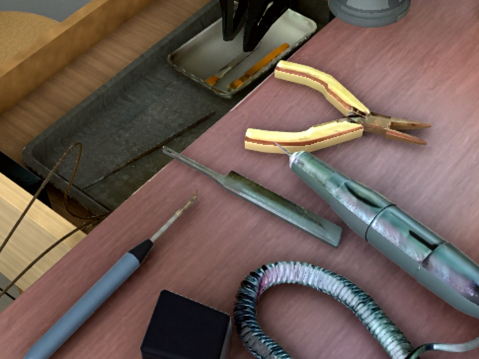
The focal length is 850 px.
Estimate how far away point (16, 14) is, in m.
1.443
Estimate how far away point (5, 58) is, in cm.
136.4
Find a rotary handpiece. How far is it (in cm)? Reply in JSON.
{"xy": [472, 288], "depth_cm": 47.1}
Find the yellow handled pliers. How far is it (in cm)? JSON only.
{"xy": [348, 101], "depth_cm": 60.8}
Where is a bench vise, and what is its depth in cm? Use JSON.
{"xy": [377, 6], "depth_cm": 66.7}
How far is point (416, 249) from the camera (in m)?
0.493
